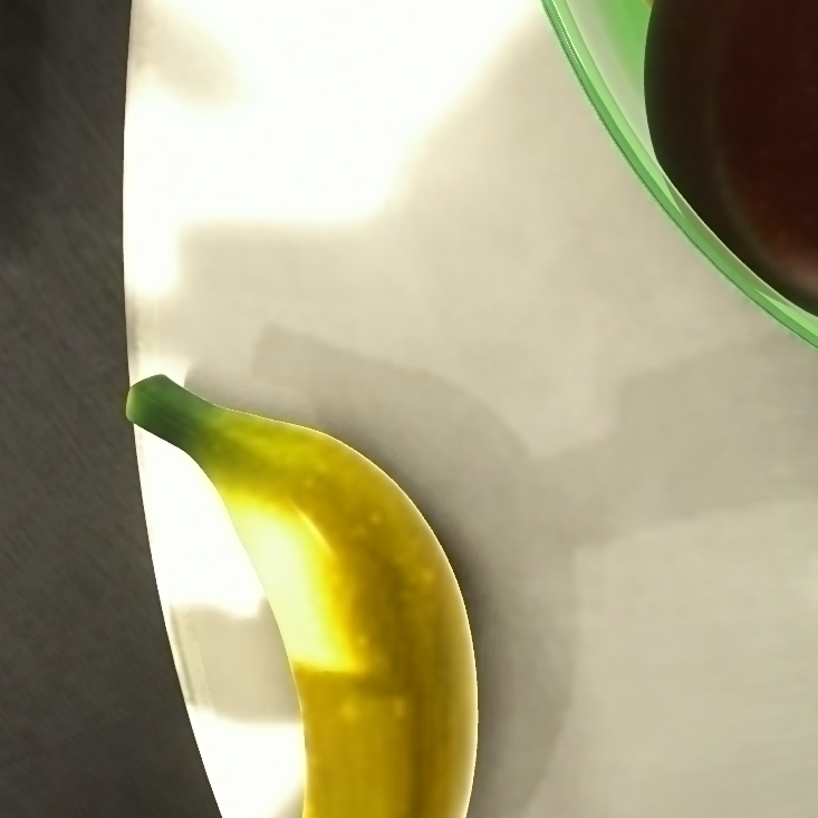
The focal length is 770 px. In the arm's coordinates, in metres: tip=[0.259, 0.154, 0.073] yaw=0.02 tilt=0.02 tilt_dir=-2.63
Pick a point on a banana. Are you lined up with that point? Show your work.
Banana: pixel (346, 610)
Going straight down, the gripper lands at: (419, 688)
Gap right in the picture ≈ -0.013 m
Gap up in the picture ≈ 0.018 m
Picture right, in the arm's axes = (cos(yaw), sin(yaw)) = (cos(0.02), sin(0.02)) = (1.000, 0.020)
Picture up, in the arm's axes = (-sin(yaw), cos(yaw)) = (-0.020, 1.000)
Move = gap right × picture right + gap up × picture up = -0.013 × (1.000, 0.020) + 0.018 × (-0.020, 1.000) = (-0.013, 0.018) m
Target = tip + move = (0.259, 0.154) + (-0.013, 0.018) = (0.246, 0.172) m
Distance to move = √((-0.013)² + 0.018²) = 0.022 m
Lined up (within 0.02 m)? 0.022 ≥ 0.02, so no
